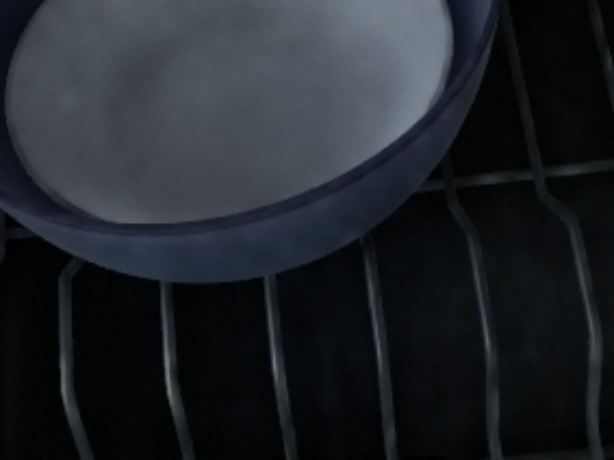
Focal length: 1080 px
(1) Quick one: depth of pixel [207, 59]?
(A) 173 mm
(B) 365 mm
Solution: B
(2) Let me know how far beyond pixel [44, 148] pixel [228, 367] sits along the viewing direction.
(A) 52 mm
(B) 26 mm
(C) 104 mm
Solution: A
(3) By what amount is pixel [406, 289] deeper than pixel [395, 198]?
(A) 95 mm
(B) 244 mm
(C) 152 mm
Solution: A
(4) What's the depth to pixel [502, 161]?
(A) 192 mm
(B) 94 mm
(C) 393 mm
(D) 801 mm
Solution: C
